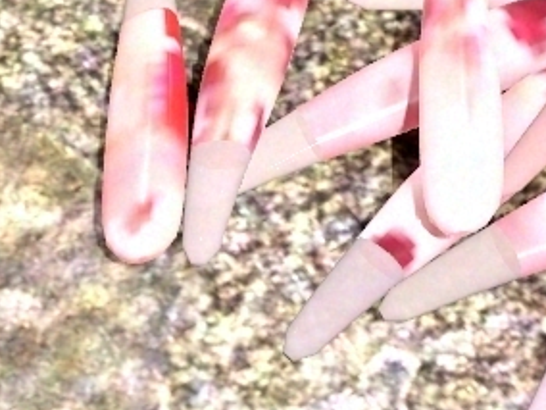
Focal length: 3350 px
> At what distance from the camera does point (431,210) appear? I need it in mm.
Its depth is about 716 millimeters.
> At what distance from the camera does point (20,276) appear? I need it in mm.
Its depth is about 735 millimeters.
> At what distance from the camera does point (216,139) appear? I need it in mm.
Its depth is about 736 millimeters.
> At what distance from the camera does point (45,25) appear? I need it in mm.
Its depth is about 777 millimeters.
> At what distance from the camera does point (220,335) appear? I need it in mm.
Its depth is about 725 millimeters.
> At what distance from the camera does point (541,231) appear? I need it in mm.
Its depth is about 725 millimeters.
